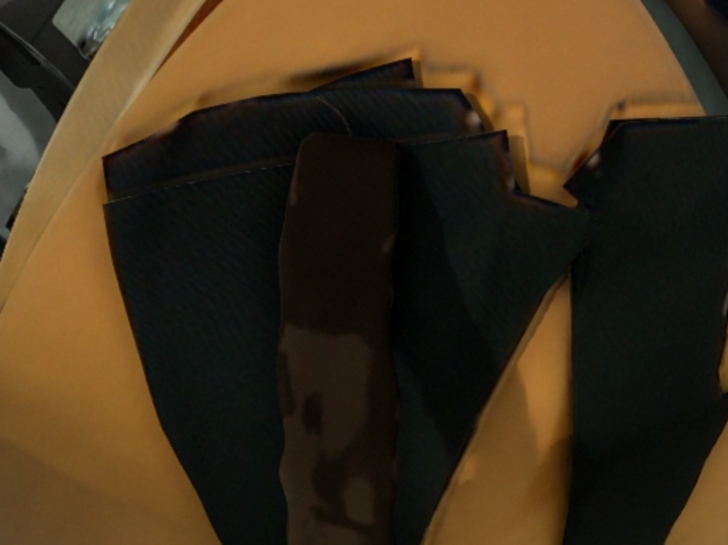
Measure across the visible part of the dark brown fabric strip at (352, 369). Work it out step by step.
Real size ≈ 2.4 cm
Opposite edges: (276, 370), (396, 369)
Size in the image = √((396 - 276)² + (370 - 369)²) = 120 px
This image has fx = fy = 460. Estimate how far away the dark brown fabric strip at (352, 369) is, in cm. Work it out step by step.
Distance from the camera = focal length · real size / size in the image = 460 · 2.4 / 120 = 9.2 cm
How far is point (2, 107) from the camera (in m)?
0.459
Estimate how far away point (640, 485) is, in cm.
14.8
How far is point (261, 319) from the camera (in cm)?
11.6
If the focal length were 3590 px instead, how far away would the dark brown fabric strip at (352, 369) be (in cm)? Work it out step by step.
Distance from the camera = focal length · real size / size in the image = 3590 · 2.4 / 120 = 71.8 cm
